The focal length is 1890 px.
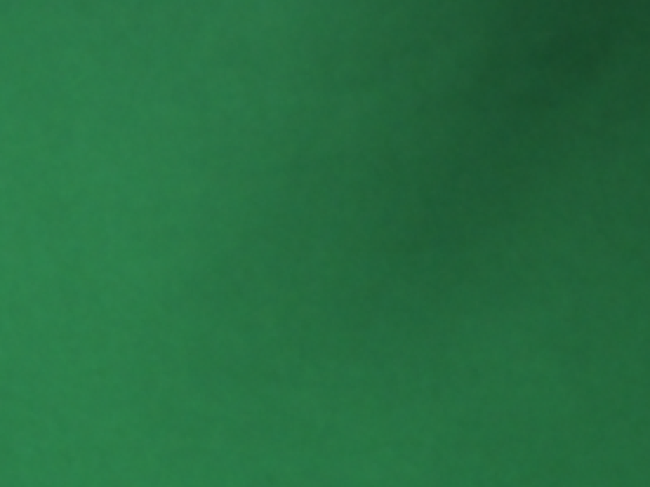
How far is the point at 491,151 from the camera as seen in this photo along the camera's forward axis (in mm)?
238

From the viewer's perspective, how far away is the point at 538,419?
245 millimetres

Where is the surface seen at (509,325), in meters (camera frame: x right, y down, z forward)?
(0.023, 0.010, 0.243)

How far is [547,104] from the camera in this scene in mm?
236

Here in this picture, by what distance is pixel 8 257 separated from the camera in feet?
0.796

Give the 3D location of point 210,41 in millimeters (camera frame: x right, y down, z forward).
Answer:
(-14, -25, 236)

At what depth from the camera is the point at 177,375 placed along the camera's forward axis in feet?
0.806

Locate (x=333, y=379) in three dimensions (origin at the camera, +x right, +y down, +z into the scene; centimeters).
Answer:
(0.1, 1.8, 24.5)

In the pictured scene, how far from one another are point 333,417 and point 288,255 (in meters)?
0.022

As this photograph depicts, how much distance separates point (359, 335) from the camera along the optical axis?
0.244 m

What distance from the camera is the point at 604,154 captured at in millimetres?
237

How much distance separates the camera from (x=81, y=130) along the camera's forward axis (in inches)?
9.39

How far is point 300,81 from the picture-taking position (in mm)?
236

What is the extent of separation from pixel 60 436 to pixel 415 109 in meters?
0.064
